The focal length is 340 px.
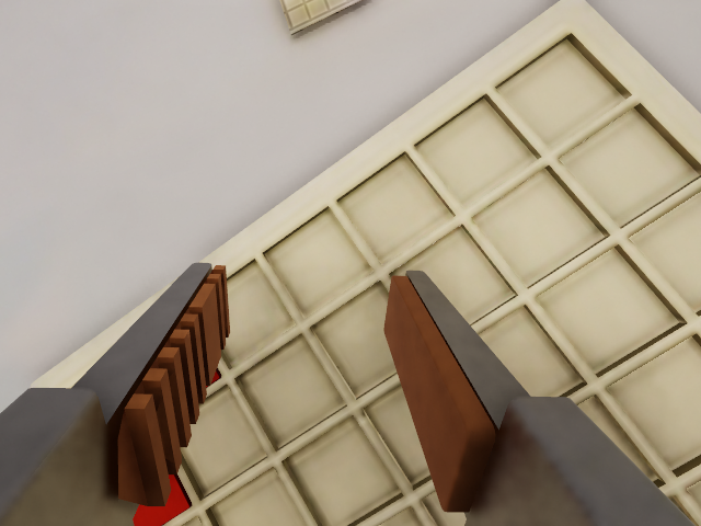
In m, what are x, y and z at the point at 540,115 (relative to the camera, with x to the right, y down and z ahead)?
(0.056, -0.044, 0.107)

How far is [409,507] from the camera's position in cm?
9.9

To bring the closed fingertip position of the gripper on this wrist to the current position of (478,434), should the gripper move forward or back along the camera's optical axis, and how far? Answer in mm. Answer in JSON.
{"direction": "back", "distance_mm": 35}

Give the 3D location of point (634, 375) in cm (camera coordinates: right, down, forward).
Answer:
(7.5, 3.0, 9.7)

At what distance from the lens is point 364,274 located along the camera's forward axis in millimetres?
107

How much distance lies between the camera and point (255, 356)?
105 mm

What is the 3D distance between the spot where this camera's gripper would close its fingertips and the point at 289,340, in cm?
3.7

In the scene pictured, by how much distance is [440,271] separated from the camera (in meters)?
0.105

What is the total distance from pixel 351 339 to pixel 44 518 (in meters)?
0.084

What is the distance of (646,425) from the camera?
0.096m

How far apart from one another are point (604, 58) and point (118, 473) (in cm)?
14.4

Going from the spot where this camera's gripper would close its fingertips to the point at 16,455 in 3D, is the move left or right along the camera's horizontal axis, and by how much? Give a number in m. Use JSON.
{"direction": "left", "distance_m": 0.016}

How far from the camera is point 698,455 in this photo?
94mm

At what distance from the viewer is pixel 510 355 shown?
10.0 centimetres

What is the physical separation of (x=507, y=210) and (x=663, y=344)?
2.01 inches

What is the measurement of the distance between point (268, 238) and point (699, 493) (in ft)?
0.435

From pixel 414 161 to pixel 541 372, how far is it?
0.070 metres

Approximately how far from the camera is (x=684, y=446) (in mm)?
94

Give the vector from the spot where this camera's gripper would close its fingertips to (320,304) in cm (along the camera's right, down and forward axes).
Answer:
(-0.1, 0.5, 3.5)

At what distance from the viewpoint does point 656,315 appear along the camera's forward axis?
9.8 centimetres

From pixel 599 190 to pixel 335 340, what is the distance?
0.087 meters

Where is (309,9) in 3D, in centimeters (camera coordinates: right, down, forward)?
(-1.5, -8.9, 11.9)
